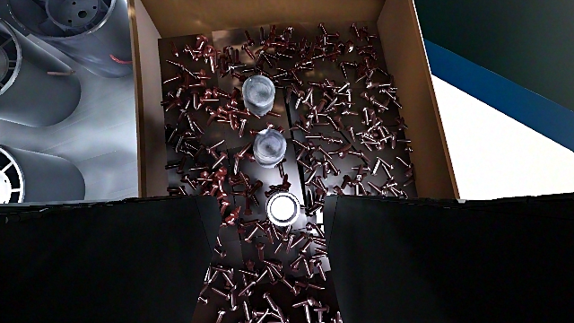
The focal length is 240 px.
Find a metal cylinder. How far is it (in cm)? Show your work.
Location: (255, 96)
Edges: (258, 75), (258, 115)
Span in the image = 115 - 75 = 40 px
Real span ~ 2.3 cm
Depth = focal length * real span / span in the image = 240 * 2.3 / 40 = 13.8 cm
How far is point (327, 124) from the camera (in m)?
0.15
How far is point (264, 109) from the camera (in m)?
0.14
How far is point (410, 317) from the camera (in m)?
0.03
